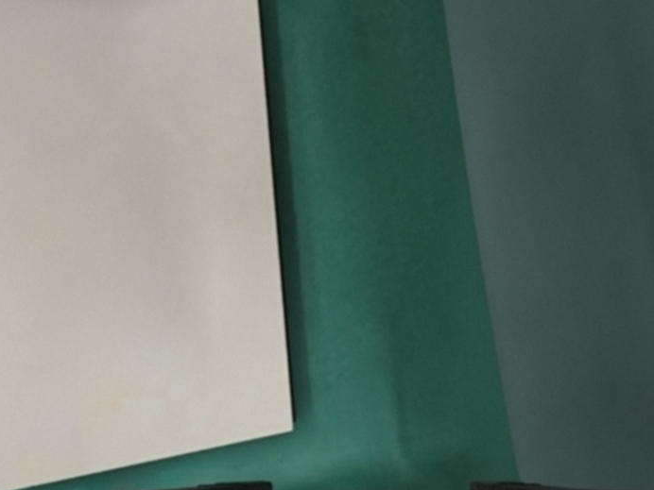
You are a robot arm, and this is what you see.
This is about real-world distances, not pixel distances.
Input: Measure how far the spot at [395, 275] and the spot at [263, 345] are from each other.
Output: 82 millimeters
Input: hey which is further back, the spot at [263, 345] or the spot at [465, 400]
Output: the spot at [465, 400]
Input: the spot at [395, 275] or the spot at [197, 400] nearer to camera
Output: the spot at [197, 400]
